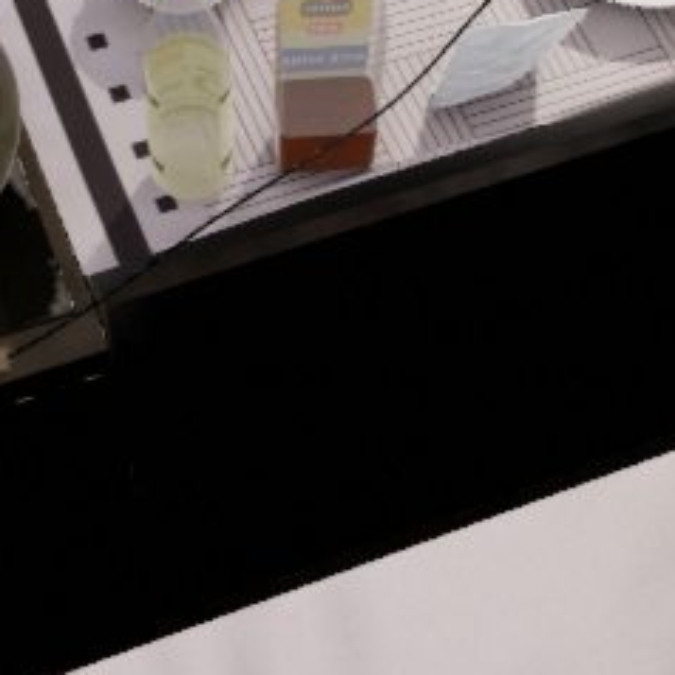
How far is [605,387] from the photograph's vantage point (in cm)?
178.3

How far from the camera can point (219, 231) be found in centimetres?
121.4

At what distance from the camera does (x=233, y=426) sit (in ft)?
4.879

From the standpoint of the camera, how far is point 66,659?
5.978 feet

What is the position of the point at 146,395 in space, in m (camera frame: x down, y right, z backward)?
(0.050, -0.164, -1.362)

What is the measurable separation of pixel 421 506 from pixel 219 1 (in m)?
0.780

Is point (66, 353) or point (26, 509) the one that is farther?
point (26, 509)

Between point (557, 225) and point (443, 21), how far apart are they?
0.686ft

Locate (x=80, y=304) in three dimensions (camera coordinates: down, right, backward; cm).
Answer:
(-2.6, -20.2, -125.4)

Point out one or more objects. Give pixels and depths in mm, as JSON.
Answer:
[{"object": "clear bottle", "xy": [199, 69], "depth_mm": 1070}, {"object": "rice wine bottle", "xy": [310, 109], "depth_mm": 1147}]

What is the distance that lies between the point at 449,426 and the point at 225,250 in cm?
53.4

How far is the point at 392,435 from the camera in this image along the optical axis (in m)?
1.660

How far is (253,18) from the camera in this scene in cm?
129.5

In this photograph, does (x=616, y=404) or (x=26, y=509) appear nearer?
(x=26, y=509)

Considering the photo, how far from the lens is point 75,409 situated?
51.18 inches

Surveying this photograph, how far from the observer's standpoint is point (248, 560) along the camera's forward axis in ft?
5.962

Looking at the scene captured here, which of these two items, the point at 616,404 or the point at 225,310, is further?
the point at 616,404

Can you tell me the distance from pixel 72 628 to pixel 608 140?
0.826m
